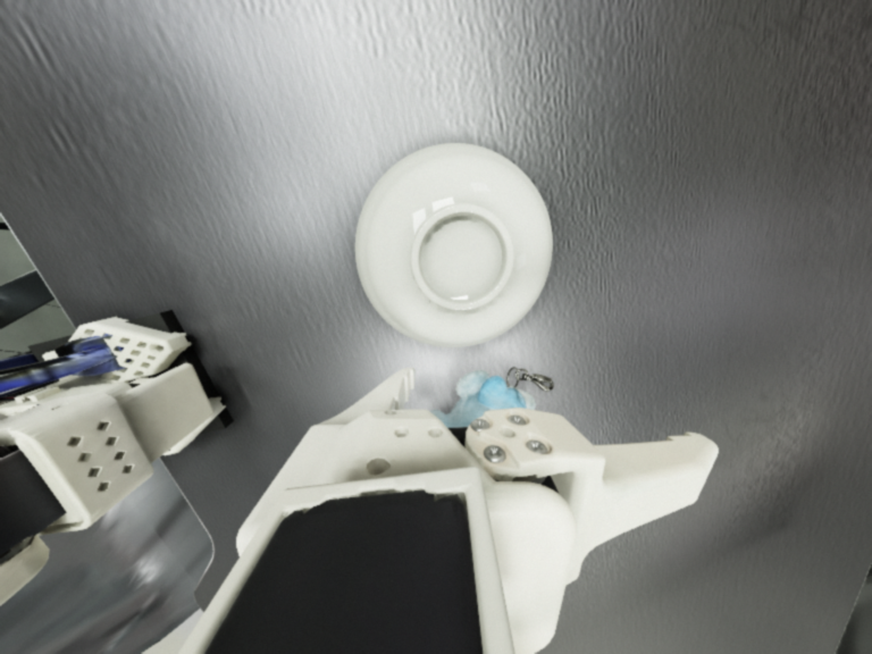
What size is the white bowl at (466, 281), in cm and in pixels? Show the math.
True span ~ 11.7 cm
Edges: (454, 143), (454, 347)
Span in the image = 347 - 143 = 204 px
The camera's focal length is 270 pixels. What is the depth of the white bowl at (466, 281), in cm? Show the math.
Depth = focal length * true span / span in the image = 270 * 11.7 / 204 = 15.5 cm
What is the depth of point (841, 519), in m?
0.280
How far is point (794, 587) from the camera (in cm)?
31.1
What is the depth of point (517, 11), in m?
0.151
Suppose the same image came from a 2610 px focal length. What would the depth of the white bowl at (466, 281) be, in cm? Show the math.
Depth = focal length * true span / span in the image = 2610 * 11.7 / 204 = 149.7 cm
